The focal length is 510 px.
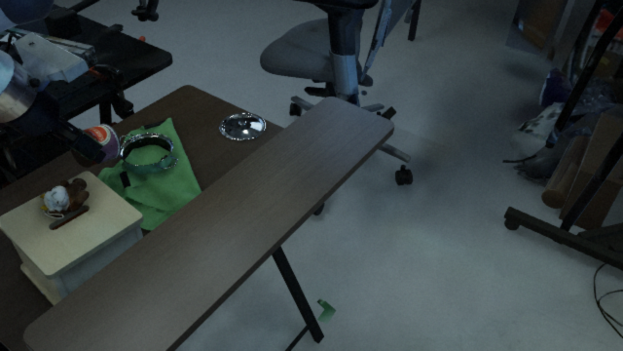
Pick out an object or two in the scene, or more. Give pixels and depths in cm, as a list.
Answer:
- steel pot lid [250,128]: 108.3 cm

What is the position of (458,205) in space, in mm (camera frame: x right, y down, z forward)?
(553, 112, 1928)

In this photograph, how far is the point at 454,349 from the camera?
4.854 ft

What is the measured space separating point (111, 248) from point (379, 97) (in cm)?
192.5

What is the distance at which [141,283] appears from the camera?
2.068 feet

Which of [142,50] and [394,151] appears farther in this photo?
[394,151]

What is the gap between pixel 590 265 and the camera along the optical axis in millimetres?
1720

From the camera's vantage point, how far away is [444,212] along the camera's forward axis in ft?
6.23

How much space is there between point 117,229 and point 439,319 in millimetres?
1128

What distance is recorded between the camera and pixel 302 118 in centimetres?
90.2

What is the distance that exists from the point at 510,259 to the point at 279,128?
1055 mm

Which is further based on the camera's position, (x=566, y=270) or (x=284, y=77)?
(x=284, y=77)

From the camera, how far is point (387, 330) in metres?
1.52

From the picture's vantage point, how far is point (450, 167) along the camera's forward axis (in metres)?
2.10

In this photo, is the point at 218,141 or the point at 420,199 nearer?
the point at 218,141

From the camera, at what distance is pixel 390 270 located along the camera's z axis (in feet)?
5.55

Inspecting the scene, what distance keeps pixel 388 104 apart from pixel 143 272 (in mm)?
1940

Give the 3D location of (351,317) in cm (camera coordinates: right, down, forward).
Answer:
(12.3, 43.1, 155.5)
